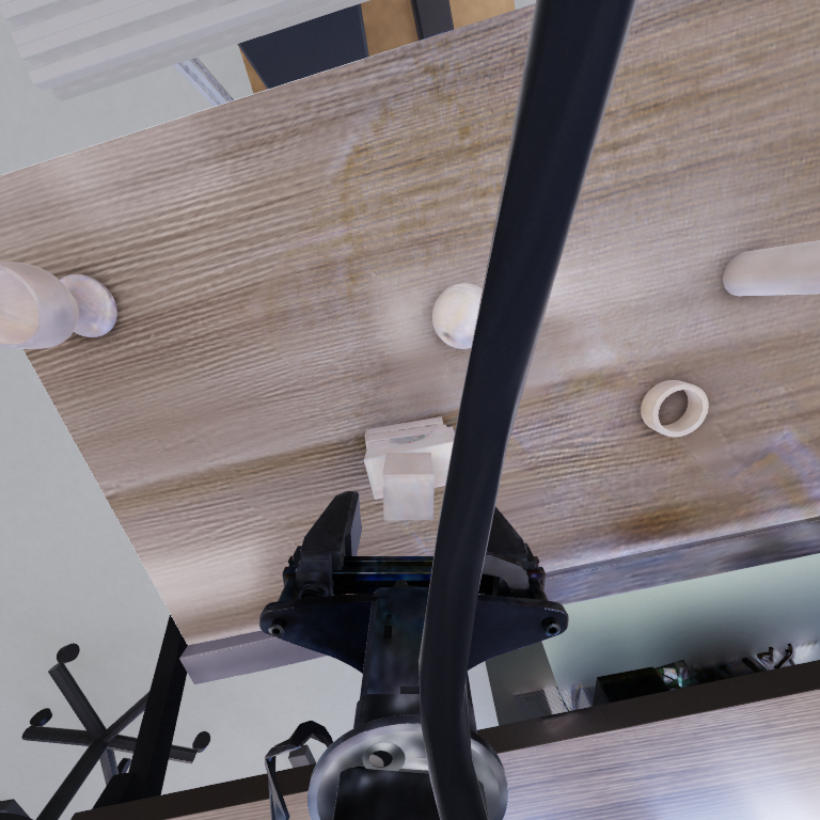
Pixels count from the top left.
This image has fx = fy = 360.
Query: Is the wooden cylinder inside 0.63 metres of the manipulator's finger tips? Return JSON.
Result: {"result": true}
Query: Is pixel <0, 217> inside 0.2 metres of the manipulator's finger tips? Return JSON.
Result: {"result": false}
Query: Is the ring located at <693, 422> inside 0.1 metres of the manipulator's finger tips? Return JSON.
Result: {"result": false}
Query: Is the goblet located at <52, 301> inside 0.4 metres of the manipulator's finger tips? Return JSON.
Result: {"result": true}
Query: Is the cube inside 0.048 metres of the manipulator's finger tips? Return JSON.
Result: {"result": true}
